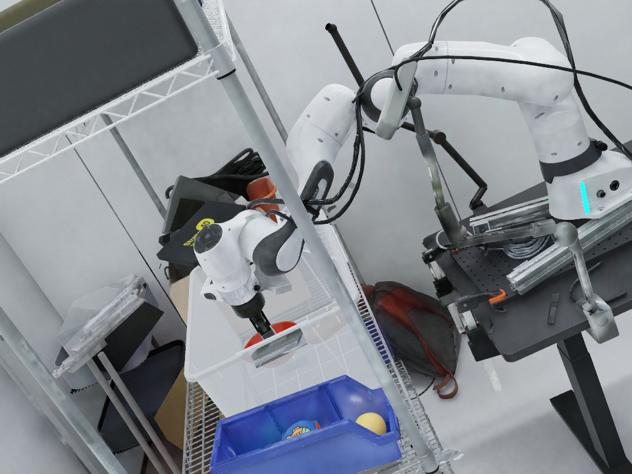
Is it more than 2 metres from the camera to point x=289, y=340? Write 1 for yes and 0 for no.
0
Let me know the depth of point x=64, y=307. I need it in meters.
Around 2.68 metres
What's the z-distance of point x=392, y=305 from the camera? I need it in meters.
Around 2.59 metres
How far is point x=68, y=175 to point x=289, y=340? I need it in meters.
Around 1.42 metres
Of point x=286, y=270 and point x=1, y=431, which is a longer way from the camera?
Point x=1, y=431
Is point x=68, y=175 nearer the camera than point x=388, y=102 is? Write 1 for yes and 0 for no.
0
